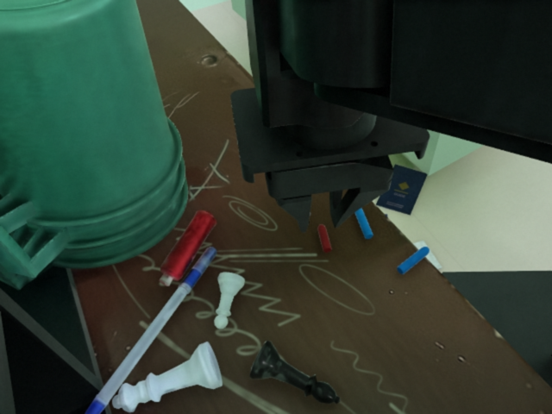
**Question:** Depth ordering question: the white pen near <110, 385> in front of the white pawn near <228, 283> relative to the camera?
(A) Yes
(B) No
**Answer:** (A)

**Question:** Depth ordering question: the spot at <36, 166> in front of the red cylinder near <202, 219> relative to the camera?
(A) No
(B) Yes
**Answer:** (B)

**Question:** Depth ordering question: the red crayon near <325, 247> in front of the dark blue booklet near <399, 194> relative to the camera?
(A) No
(B) Yes
**Answer:** (B)

**Question:** Depth ordering question: the spot at <412, 178> in front of the spot at <172, 193> relative to the camera?
(A) No
(B) Yes
**Answer:** (A)

**Question:** Depth ordering question: the spot at <537, 3> in front of the blue crayon near <360, 216> relative to the camera?
(A) Yes
(B) No
**Answer:** (A)

**Question:** Depth ordering question: the spot at <29, 30> in front of the spot at <332, 46> relative to the camera?
(A) Yes
(B) No
**Answer:** (B)

